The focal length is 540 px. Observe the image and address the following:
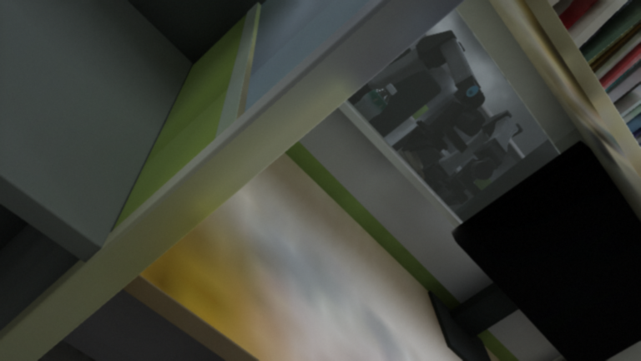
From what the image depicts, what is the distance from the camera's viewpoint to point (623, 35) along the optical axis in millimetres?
1107

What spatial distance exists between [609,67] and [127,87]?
0.95 m

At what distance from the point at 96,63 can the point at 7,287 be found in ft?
1.08

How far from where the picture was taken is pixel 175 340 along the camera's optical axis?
1329mm

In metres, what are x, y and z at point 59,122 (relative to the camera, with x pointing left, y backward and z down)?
(0.271, -0.558, -0.060)

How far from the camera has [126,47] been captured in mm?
809

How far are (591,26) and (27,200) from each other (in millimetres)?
1039

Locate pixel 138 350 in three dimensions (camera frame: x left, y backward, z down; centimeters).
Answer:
(45.4, -133.7, 42.3)

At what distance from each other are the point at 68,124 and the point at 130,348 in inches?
36.34

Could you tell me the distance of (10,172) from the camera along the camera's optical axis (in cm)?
45.8

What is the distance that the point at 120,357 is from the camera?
4.408 ft

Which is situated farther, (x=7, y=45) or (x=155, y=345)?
(x=155, y=345)

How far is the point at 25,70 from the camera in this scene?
1.864 feet

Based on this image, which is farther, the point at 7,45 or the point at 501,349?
the point at 501,349

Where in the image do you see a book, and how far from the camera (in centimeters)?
(608, 74), 112.0 centimeters

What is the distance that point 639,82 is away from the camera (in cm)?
117.7

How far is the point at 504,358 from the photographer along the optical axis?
1.43m

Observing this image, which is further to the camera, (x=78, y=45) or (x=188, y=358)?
(x=188, y=358)
